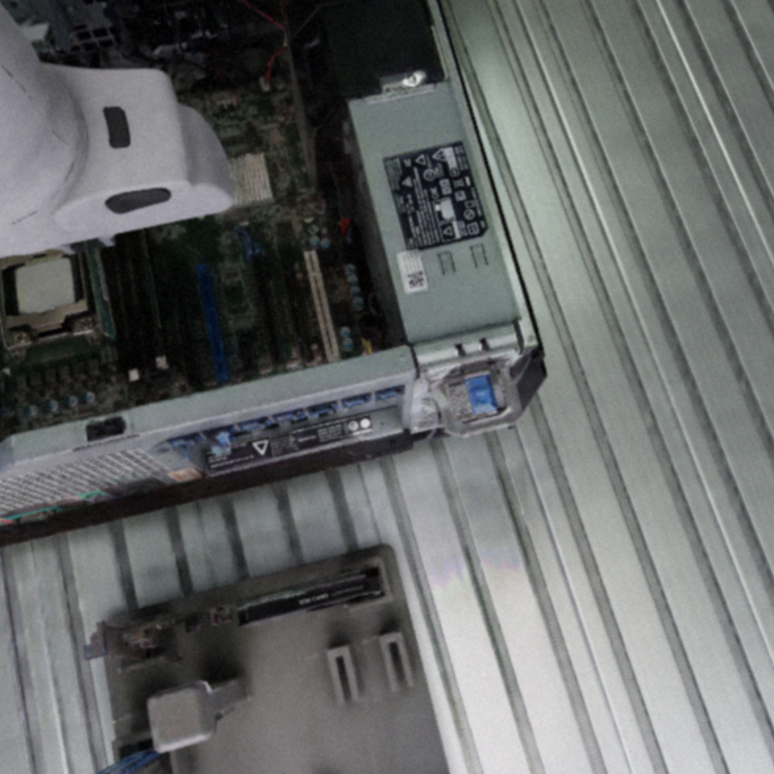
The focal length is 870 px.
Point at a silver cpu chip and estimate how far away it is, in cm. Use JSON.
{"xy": [41, 281], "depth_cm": 64.8}
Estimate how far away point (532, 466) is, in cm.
64.8
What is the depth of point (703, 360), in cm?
67.4
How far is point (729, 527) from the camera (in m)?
0.637
